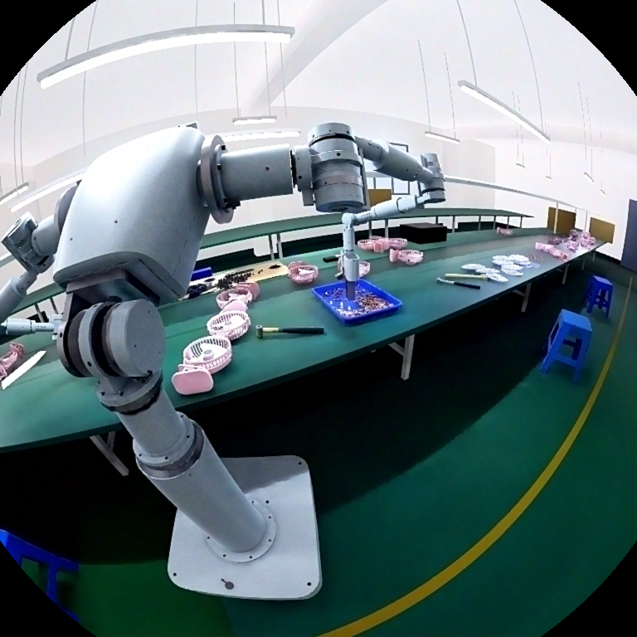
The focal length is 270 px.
the blue plastic stool at (570, 328) distance to camera = 136 cm.
farther from camera (the spot at (449, 391) vs the blue tray at (390, 299)) = The spot at (449, 391).
camera proximity the pink fan at (234, 316) vs the spot at (384, 415) = The pink fan at (234, 316).
range to the spot at (73, 188) = 34 cm.
the spot at (436, 531) camera distance = 83 cm.
d(the spot at (255, 131), the pink fan at (234, 316)) = 118 cm.
Euclidean the blue plastic stool at (570, 328)–the blue tray at (390, 299) = 158 cm.
